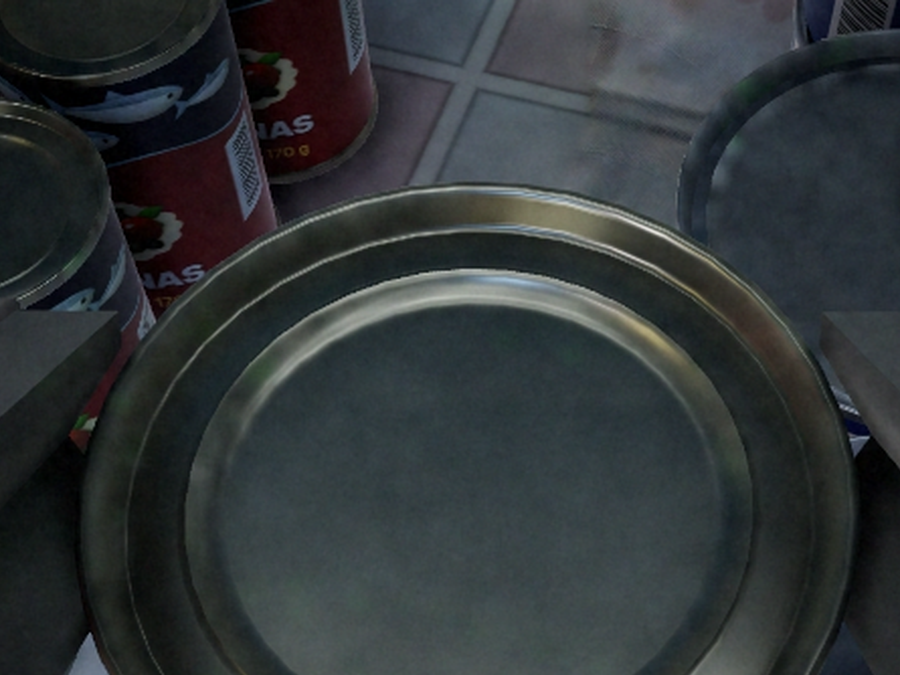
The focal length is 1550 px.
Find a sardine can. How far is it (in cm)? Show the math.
Position in the image: (407, 671)
Edge pixels: (77, 574), (855, 574)
Apparent span = 855 - 77 = 778 px
Actual span ~ 5.3 cm
Distance = focal length * actual span / apparent span = 1550 * 5.3 / 778 = 10.6 cm
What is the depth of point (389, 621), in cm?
10.7
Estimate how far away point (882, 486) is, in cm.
11.2
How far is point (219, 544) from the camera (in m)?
0.110
